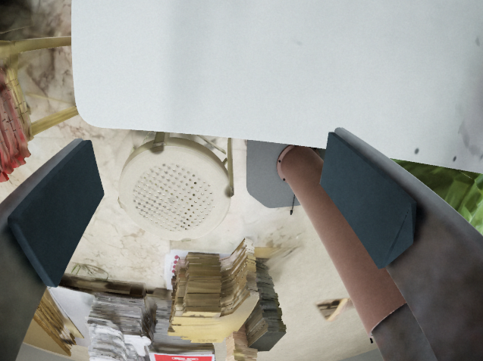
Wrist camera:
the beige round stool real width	12.0 in
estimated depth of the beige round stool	24.2 in
